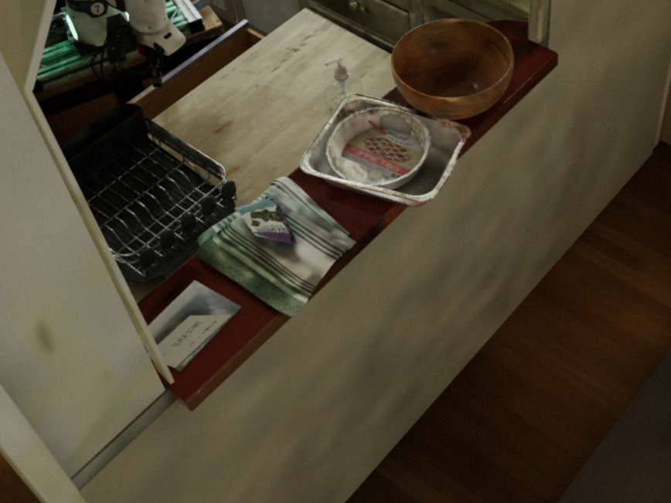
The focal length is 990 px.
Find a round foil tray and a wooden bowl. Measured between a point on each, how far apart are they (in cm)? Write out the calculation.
Round foil tray: pixel (362, 144), depth ≈ 223.7 cm
Wooden bowl: pixel (470, 53), depth ≈ 237.6 cm
Gap in the image plane ≈ 33.7 cm
Depth gap = 237.6 - 223.7 = 13.9 cm
Straight-line distance = √(gap in the image plane² + depth gap²) = √(33.7² + 13.9²) = 36.5 cm
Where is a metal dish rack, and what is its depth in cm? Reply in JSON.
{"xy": [198, 160], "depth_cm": 235.0}
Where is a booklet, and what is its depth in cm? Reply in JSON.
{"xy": [197, 318], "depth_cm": 195.6}
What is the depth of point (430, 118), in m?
2.222
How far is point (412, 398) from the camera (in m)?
2.886
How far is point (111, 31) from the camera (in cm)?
232.7
